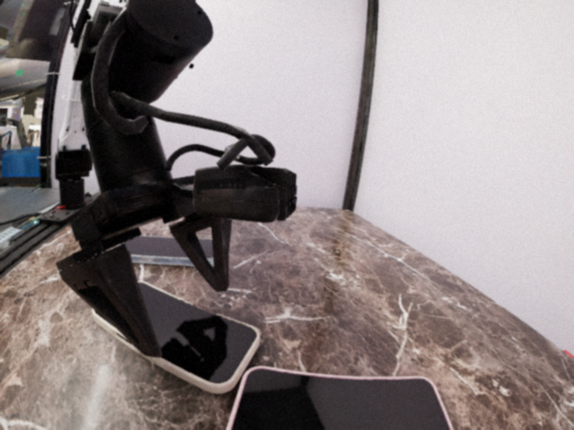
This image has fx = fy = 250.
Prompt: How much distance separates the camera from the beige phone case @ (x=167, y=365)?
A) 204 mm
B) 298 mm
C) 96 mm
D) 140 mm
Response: D

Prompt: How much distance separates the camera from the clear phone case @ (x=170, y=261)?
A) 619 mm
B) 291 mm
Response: B

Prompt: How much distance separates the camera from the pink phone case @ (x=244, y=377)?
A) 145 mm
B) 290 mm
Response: A

